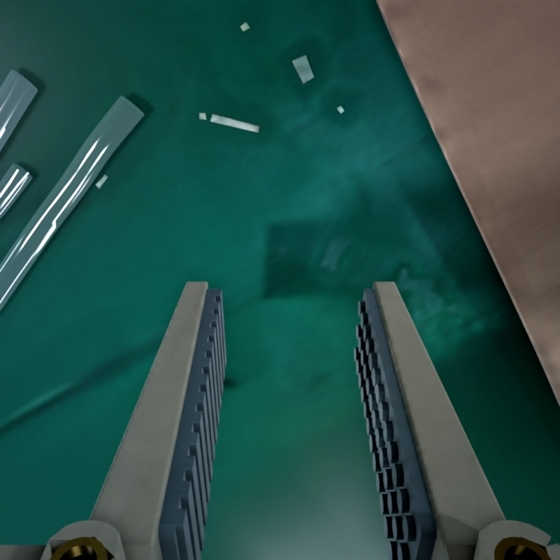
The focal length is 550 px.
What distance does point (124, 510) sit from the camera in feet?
0.224

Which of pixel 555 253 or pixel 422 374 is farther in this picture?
pixel 555 253

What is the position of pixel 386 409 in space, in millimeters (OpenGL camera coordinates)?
(17, -20, -87)

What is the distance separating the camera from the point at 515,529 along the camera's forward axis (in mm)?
60

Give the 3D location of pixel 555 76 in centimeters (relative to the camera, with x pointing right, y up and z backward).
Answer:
(5.5, 4.1, -11.1)

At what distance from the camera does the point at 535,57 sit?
109 mm

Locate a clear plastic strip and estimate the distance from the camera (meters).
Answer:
(100, 144), 0.118 meters

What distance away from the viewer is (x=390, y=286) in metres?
0.111

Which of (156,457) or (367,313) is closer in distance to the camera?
(156,457)

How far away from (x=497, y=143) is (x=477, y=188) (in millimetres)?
10

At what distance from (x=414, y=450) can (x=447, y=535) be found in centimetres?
1.3

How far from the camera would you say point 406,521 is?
70 millimetres

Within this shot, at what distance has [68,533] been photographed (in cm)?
6.0

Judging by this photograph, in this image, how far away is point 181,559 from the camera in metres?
0.071

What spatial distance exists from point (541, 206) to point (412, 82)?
42 millimetres

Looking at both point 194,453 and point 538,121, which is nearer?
point 194,453

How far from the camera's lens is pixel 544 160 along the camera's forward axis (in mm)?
119
